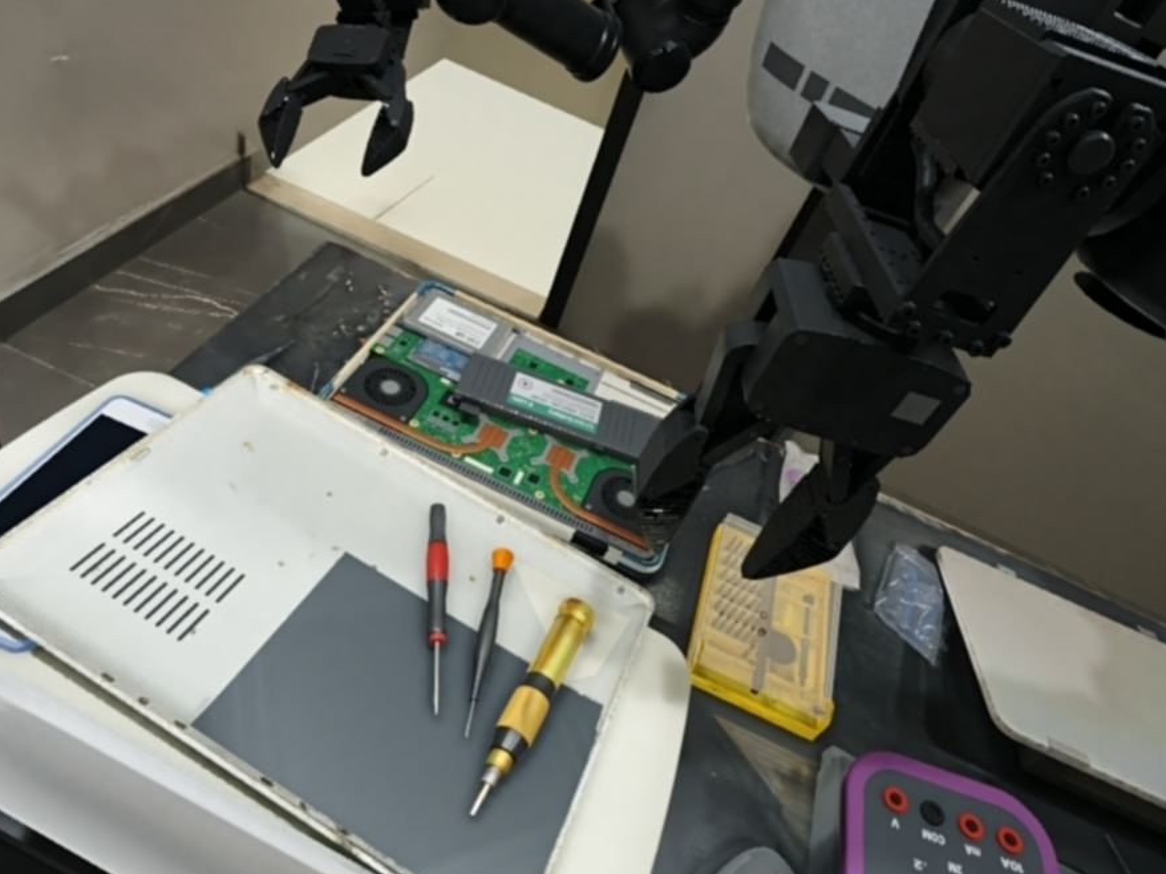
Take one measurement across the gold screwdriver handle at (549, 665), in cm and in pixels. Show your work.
Actual size ~ 10.1 cm
Edge pixels: (502, 756), (583, 601)
Size in the image = sqrt((583 - 502)**2 + (756 - 601)**2) = 175 px
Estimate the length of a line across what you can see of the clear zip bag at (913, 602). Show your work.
Actual size ~ 6.5 cm
Edge pixels: (875, 596), (943, 608)
Size in the image = sqrt((943 - 875)**2 + (608 - 596)**2) = 69 px
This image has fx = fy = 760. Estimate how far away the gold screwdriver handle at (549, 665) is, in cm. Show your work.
Distance = focal length * actual size / size in the image = 760 * 10.1 / 175 = 43.9 cm
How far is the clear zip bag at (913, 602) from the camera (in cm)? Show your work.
Distance = focal length * actual size / size in the image = 760 * 6.5 / 69 = 71.6 cm
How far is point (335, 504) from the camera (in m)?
0.482
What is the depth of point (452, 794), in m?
0.376
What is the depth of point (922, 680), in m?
0.658
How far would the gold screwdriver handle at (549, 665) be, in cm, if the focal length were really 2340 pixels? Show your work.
Distance = focal length * actual size / size in the image = 2340 * 10.1 / 175 = 135.1 cm
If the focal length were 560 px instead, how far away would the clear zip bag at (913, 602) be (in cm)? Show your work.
Distance = focal length * actual size / size in the image = 560 * 6.5 / 69 = 52.8 cm
